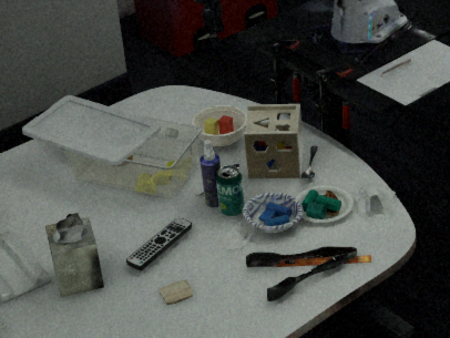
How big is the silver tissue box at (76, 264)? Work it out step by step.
True size ≈ 18.3 cm
Endpoints: (66, 217), (83, 292)
Size in pixels = √((83 − 66)² + (292 − 217)²) = 77 px
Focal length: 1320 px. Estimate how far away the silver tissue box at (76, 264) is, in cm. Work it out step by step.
Depth = focal length × true size / size in pixels = 1320 × 18.3 / 77 = 313.7 cm
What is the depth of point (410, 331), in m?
3.94
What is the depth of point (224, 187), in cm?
327.4
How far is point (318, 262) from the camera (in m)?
3.16
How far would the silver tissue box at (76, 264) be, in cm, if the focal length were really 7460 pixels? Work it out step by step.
Depth = focal length × true size / size in pixels = 7460 × 18.3 / 77 = 1773.0 cm
